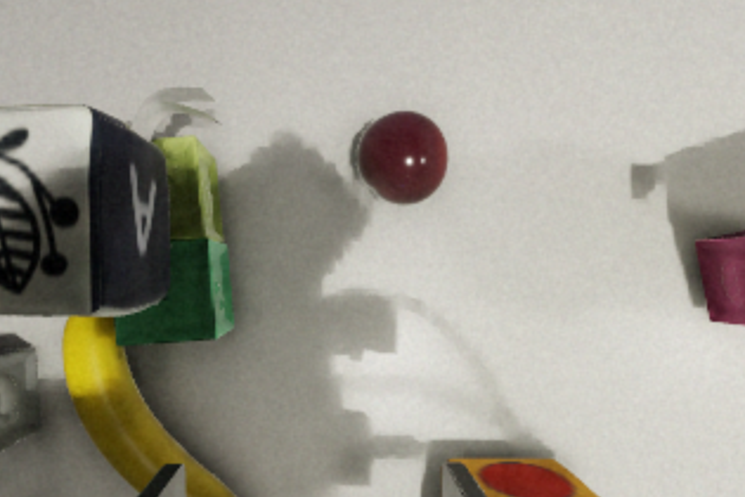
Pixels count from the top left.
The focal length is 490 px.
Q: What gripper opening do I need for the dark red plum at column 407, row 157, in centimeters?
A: Roughly 5.1 centimeters
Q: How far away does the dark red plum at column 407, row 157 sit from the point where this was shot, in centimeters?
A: Roughly 26.4 centimeters
